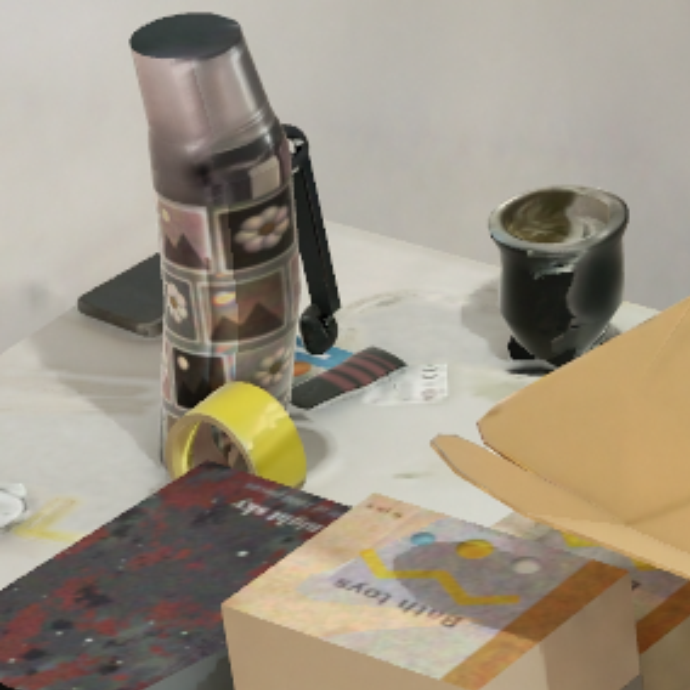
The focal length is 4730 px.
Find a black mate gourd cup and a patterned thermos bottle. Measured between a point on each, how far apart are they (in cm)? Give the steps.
Black mate gourd cup: at (552, 290), depth ≈ 329.4 cm
Patterned thermos bottle: at (219, 273), depth ≈ 315.1 cm
Offset in the image plane ≈ 21.5 cm
Depth offset = 329.4 - 315.1 = 14.3 cm
Straight-line distance = √(offset in the image plane² + depth offset²) = √(21.5² + 14.3²) = 25.8 cm
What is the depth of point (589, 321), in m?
3.312
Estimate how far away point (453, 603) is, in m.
2.813
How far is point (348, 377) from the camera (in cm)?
333.7
